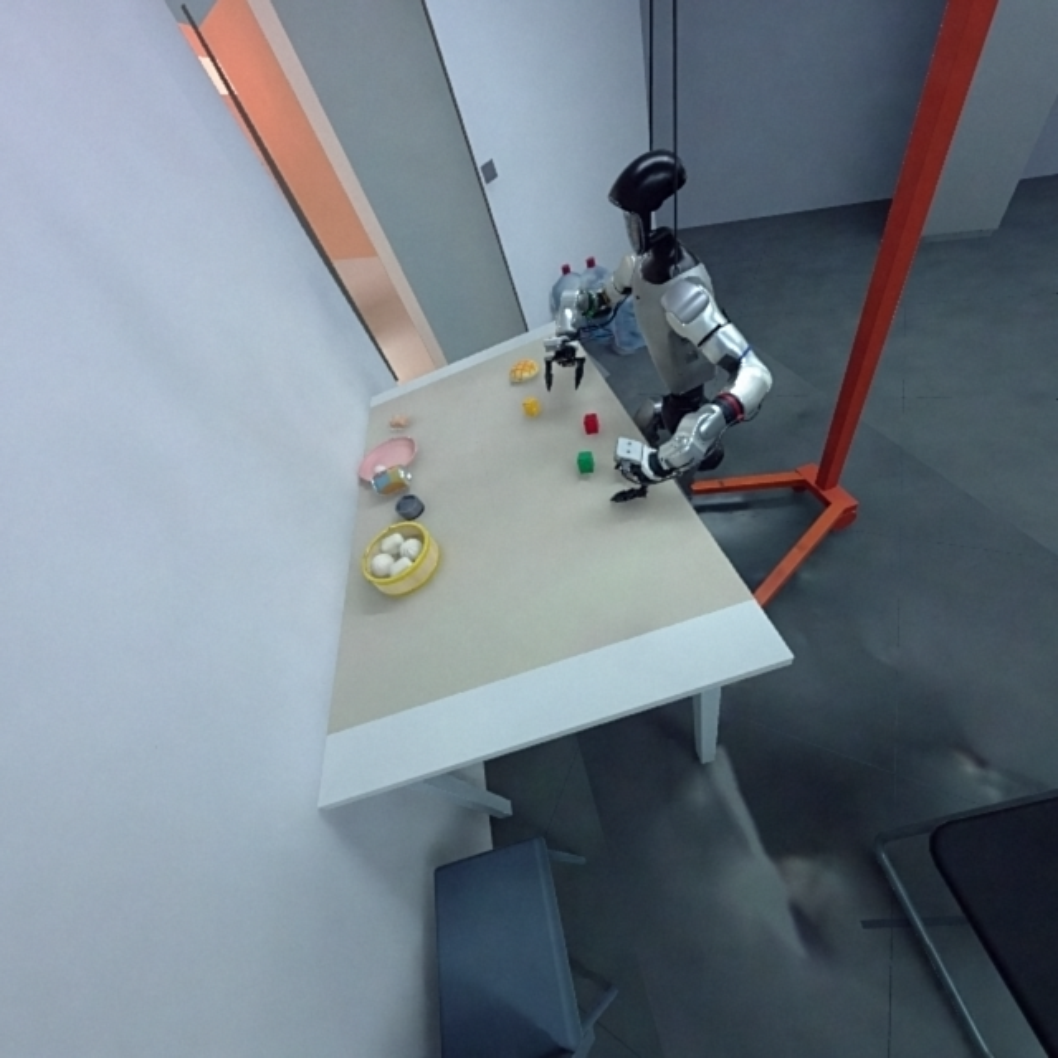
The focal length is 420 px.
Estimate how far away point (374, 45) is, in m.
1.647
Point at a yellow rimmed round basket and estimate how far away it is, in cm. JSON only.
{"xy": [407, 586], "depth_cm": 90.9}
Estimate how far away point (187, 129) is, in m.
1.055
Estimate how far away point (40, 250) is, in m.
0.583
